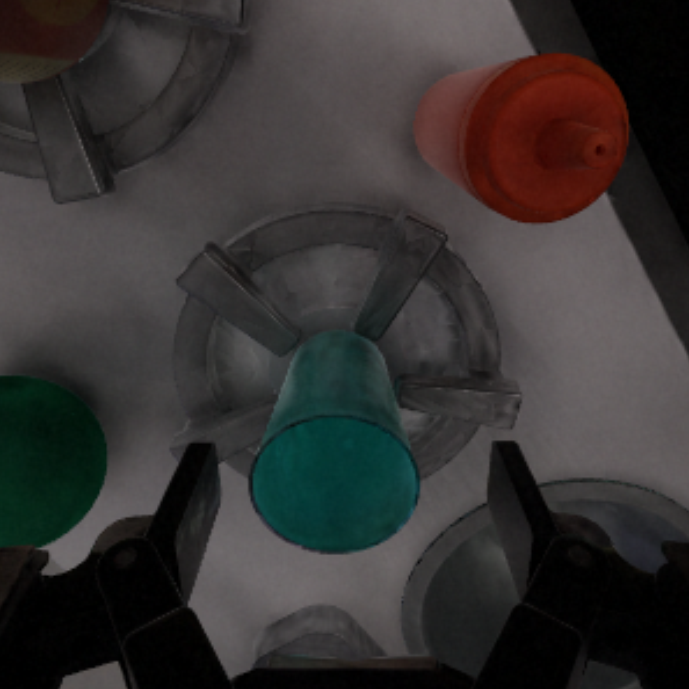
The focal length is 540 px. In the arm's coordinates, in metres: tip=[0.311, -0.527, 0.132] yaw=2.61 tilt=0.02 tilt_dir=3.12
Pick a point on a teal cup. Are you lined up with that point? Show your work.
Teal cup: pixel (356, 453)
Going straight down, the gripper lands at: (349, 367)
Offset right in the image ~ 0.002 m
Offset up in the image ~ -0.022 m
Image right, in the arm's axes = (cos(yaw), sin(yaw)) = (cos(2.61), sin(2.61)) = (-0.862, 0.507)
Image up, in the arm's axes = (-sin(yaw), cos(yaw)) = (-0.507, -0.862)
Move = offset right * image right + offset up * image up = 0.002 * (-0.862, 0.507) + (-0.022) * (-0.507, -0.862) = (0.009, 0.020) m
Goal = tip + move = (0.311, -0.527) + (0.009, 0.020) = (0.320, -0.507) m
Length of the move = sqrt(0.009**2 + 0.020**2) = 0.022 m
Lined up (within 0.02 m)? 0.022 >= 0.02, so no
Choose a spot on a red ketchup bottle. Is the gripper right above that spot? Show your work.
Red ketchup bottle: pixel (441, 128)
Going straight down, the gripper lands at: (349, 367)
Offset right in the image ~ 0.024 m
Offset up in the image ~ 0.093 m
Image right, in the arm's axes = (cos(yaw), sin(yaw)) = (cos(2.61), sin(2.61)) = (-0.862, 0.507)
Image up, in the arm's axes = (-sin(yaw), cos(yaw)) = (-0.507, -0.862)
Move = offset right * image right + offset up * image up = 0.024 * (-0.862, 0.507) + 0.093 * (-0.507, -0.862) = (-0.068, -0.068) m
Goal = tip + move = (0.311, -0.527) + (-0.068, -0.068) = (0.243, -0.595) m
Length of the move = sqrt((-0.068)**2 + (-0.068)**2) = 0.096 m
Lined up (within 0.02 m)? 0.096 >= 0.02, so no
